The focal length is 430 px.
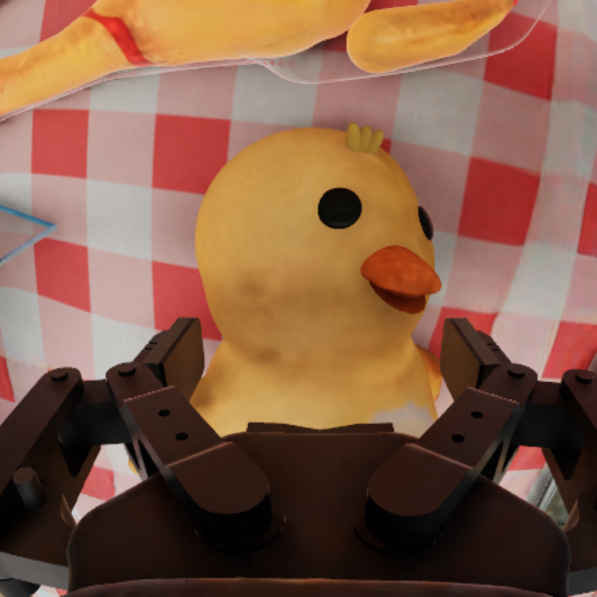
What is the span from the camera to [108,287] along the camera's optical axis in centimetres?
23.3

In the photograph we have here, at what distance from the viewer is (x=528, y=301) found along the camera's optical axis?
223mm

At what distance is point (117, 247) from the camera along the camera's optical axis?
0.224 m

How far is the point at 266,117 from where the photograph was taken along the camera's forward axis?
7.72 inches

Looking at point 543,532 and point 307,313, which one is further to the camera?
point 307,313

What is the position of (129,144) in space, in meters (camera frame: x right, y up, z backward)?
(-0.091, 0.080, -0.204)

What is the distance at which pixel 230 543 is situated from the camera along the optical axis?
56mm

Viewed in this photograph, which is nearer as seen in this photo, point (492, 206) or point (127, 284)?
point (492, 206)

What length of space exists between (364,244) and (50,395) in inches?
3.87

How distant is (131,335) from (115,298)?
0.079 ft

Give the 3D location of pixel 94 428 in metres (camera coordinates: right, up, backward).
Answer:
(-0.054, -0.035, -0.102)

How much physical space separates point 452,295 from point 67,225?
0.224 meters

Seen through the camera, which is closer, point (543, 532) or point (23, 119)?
point (543, 532)

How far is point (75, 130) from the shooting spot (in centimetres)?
20.2

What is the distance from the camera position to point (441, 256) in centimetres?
21.6

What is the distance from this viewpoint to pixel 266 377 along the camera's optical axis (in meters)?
0.146

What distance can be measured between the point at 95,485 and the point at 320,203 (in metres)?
0.300
